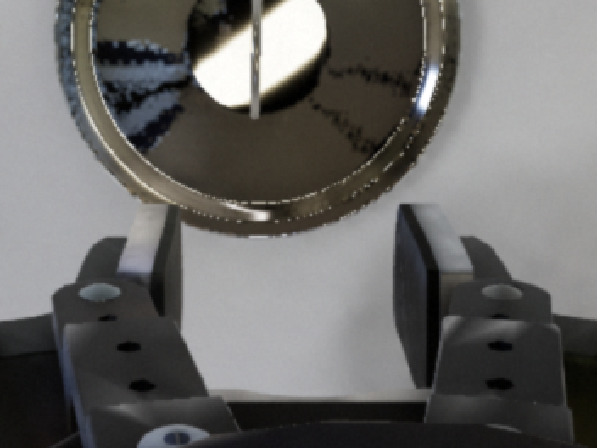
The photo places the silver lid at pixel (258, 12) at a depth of 273 millimeters.
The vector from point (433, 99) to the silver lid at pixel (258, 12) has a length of 50 millimeters.
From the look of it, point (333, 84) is 290 millimeters from the camera.
